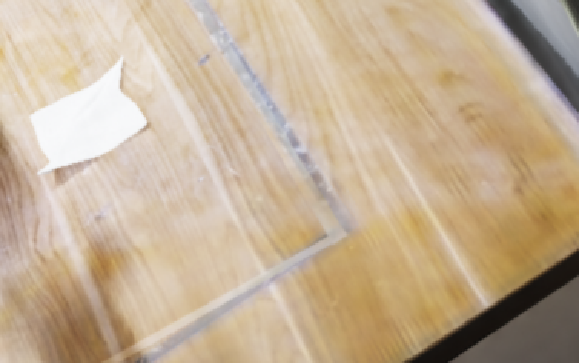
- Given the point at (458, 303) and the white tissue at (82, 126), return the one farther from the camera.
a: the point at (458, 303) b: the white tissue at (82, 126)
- b
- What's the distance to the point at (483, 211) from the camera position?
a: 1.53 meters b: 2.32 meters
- b
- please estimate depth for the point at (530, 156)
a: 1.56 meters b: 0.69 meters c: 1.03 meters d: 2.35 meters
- d
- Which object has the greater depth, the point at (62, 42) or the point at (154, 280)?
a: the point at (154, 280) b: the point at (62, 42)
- b
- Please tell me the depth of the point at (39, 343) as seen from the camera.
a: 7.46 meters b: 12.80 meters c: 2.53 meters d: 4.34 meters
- c
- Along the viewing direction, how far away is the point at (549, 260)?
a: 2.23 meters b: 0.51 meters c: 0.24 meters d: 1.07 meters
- a
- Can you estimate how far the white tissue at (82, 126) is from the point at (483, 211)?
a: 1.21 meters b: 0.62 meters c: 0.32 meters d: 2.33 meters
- b
